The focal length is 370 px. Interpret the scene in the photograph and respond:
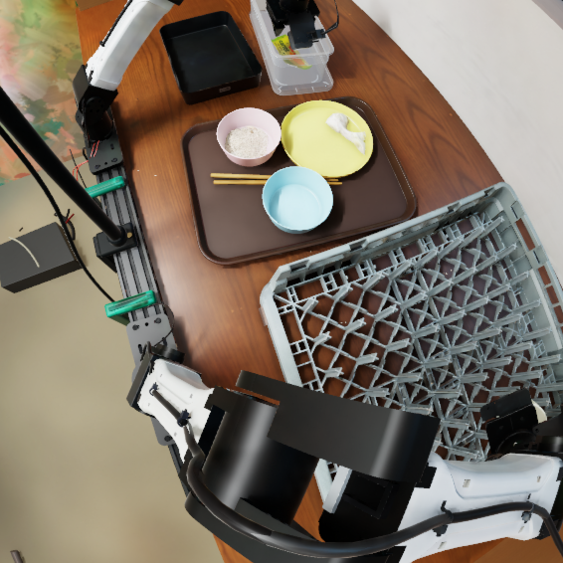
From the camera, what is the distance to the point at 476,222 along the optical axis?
2.170 ft

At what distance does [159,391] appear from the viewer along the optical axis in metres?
0.331

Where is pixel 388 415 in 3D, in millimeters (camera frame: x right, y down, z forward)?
(45, 56, 147)

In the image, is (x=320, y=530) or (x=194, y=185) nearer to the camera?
(x=320, y=530)

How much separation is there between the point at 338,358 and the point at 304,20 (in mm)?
632

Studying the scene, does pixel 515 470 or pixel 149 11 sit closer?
pixel 515 470

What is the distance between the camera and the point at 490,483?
16.8 cm

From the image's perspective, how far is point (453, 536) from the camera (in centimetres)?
15.4

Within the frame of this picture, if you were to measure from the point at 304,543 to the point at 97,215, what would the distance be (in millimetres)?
496

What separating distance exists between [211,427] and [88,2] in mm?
1177

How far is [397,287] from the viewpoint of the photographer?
61.6 cm

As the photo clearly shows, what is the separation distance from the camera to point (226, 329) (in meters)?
0.597

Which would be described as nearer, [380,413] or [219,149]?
[380,413]

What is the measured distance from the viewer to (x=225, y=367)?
0.581 metres

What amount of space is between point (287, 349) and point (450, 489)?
43.2cm

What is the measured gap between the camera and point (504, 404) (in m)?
0.407

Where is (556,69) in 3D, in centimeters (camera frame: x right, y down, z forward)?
(50.3, -31.3, 45.6)
